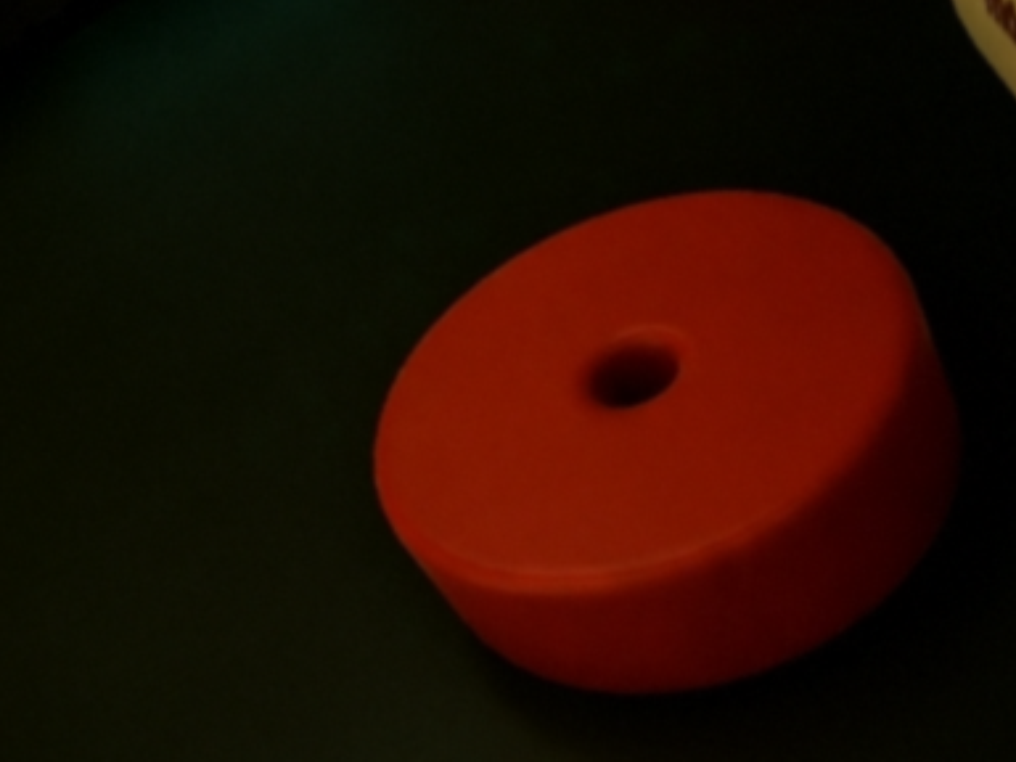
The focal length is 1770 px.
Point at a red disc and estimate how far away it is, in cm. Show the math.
Position in the image: (628, 488)
Opposite edges: (402, 543), (936, 352)
Size in the image = √((936 − 402)² + (543 − 352)²) = 567 px
Physical size ≈ 3.4 cm
Depth = focal length × physical size ÷ size in the image = 1770 × 3.4 ÷ 567 = 10.6 cm
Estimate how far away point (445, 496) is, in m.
0.11
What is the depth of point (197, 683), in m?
0.12
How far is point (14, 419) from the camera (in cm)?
15.0
